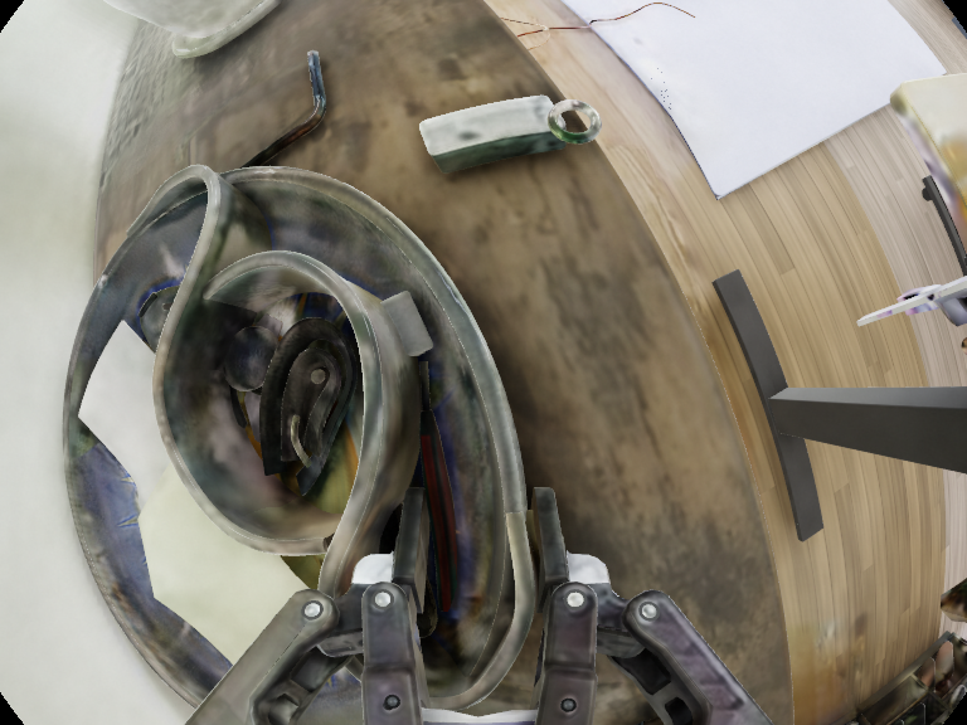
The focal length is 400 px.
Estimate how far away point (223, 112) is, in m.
0.196
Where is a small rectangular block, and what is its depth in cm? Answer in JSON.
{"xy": [485, 141], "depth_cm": 13.8}
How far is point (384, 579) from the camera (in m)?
0.098
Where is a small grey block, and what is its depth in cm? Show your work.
Position in the image: (417, 340)
Edge pixels: (394, 295), (422, 353)
Apparent span = sqrt((422 - 394)^2 + (353 - 295)^2) = 64 px
Physical span ≈ 2.1 cm
Distance from the camera = focal length * physical span / apparent span = 400 * 2.1 / 64 = 13.1 cm
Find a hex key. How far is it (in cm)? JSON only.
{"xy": [321, 110], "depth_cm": 17.1}
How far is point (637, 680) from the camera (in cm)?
8.1
